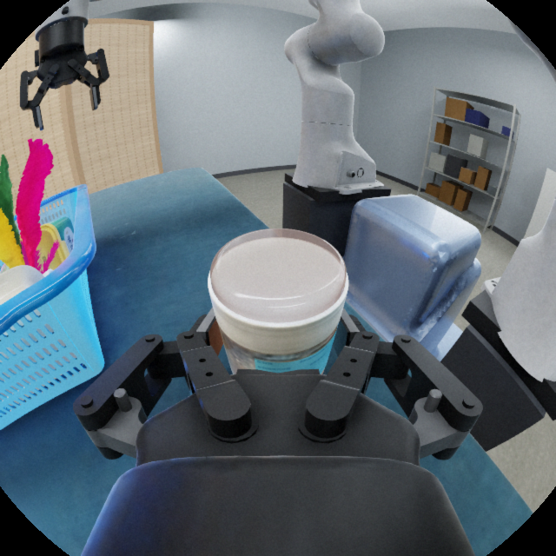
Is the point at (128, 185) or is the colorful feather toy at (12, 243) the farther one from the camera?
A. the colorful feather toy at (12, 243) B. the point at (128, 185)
B
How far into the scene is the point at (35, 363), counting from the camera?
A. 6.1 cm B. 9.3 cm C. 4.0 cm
B
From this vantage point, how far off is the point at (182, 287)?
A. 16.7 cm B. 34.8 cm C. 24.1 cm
C
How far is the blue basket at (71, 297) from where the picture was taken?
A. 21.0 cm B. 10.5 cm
B
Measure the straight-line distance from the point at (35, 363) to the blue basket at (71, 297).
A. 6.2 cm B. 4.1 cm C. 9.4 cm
A
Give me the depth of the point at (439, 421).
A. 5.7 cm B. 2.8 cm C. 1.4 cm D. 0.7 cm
A
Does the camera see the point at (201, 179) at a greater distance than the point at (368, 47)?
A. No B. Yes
B
